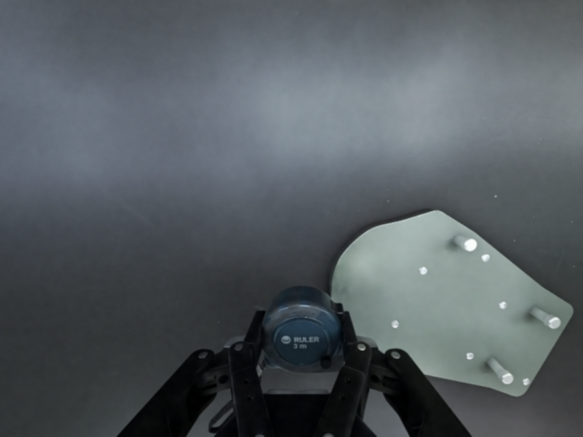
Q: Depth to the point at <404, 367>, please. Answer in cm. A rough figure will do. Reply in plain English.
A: Its depth is about 11 cm.
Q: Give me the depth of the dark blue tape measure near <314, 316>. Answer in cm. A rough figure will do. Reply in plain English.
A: Maybe 15 cm.
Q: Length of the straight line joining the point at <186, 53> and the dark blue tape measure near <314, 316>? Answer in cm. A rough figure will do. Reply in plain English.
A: That's roughly 27 cm.
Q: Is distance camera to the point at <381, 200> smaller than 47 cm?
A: Yes.
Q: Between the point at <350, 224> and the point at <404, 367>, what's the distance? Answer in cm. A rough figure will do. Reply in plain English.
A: approx 15 cm
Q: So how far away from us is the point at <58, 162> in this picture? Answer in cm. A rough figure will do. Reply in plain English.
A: Maybe 25 cm.
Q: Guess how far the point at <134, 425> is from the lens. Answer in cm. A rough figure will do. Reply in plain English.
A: Roughly 10 cm.
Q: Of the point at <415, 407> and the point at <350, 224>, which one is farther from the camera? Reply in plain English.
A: The point at <350, 224> is deeper.
